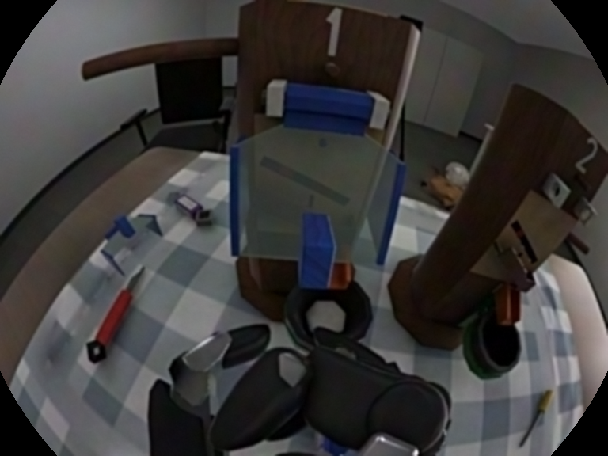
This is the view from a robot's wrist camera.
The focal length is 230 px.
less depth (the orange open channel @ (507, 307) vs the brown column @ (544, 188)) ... the brown column
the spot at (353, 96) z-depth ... 8.9 cm
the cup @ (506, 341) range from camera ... 14.9 cm
